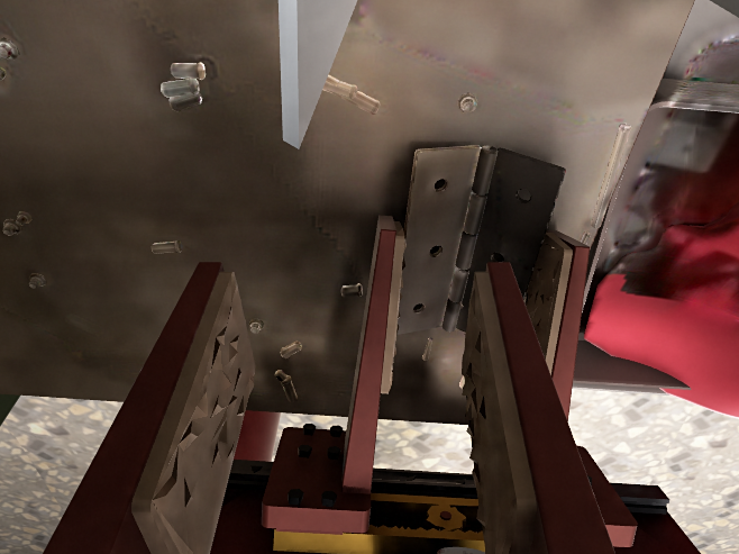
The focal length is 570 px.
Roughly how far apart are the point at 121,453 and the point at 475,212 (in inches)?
4.00

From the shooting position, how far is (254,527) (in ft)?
0.481

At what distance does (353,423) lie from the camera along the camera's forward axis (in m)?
0.136

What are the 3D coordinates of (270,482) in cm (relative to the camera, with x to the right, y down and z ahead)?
(-2.5, 5.2, 14.3)

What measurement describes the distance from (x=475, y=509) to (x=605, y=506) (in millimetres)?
33

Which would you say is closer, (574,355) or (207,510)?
(207,510)

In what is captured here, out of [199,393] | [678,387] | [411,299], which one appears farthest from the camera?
[678,387]

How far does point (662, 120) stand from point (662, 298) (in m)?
0.100

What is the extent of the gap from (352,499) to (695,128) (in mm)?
240

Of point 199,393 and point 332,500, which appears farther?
point 332,500

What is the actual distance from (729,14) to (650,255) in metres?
0.120

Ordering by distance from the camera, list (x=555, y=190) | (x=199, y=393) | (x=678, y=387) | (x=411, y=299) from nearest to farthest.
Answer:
(x=199, y=393), (x=555, y=190), (x=411, y=299), (x=678, y=387)

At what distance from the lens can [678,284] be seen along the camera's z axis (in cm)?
30.1

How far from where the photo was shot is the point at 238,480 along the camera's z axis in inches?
6.38

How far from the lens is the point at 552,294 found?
13.2cm

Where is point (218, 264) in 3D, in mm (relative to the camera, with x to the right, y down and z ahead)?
(-23, -2, 87)

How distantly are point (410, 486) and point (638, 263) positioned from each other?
0.205 metres

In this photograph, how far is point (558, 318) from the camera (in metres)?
0.131

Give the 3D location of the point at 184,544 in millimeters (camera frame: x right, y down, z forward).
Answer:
(-21, 30, 65)

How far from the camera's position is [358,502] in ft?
0.451

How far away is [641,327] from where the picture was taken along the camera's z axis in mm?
323

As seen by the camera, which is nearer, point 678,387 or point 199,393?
point 199,393

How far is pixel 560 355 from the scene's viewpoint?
0.132m
